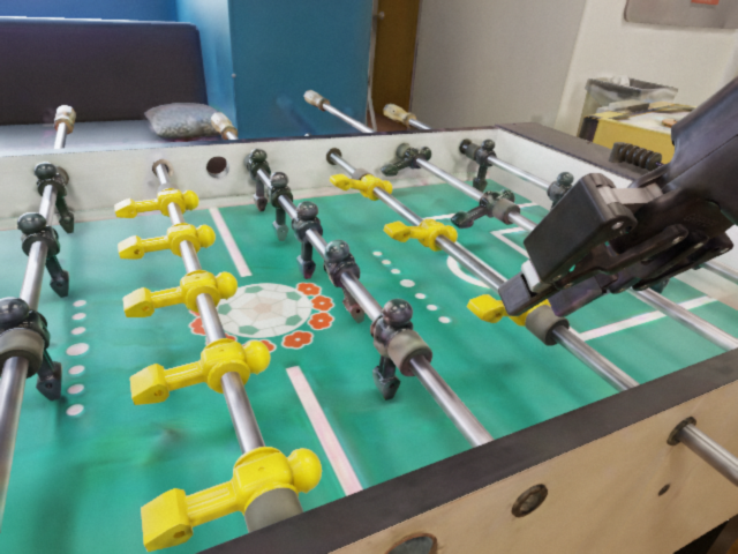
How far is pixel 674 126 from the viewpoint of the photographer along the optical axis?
239mm

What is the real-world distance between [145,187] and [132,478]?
21.03 inches

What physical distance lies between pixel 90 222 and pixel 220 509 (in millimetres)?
647

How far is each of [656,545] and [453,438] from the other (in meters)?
0.27

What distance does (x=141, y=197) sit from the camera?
2.613 feet

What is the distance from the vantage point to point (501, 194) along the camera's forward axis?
2.417 feet

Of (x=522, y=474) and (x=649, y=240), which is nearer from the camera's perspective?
(x=649, y=240)

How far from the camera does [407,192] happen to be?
98.7 cm

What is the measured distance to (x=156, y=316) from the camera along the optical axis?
57.4 centimetres

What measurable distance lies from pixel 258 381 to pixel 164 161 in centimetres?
46.3

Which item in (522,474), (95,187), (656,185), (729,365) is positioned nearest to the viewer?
(656,185)

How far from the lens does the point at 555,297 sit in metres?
0.34

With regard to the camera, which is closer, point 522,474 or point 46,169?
point 522,474

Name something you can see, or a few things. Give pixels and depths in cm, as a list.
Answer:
- goalie rod [482, 154]: 95.8 cm

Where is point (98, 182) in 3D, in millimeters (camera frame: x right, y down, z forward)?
(-420, -146, 758)

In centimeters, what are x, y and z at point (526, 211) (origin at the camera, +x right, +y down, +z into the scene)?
(30.1, -12.5, 93.6)

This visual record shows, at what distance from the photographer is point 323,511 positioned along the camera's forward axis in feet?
0.84

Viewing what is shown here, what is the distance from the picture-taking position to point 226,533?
13.97 inches
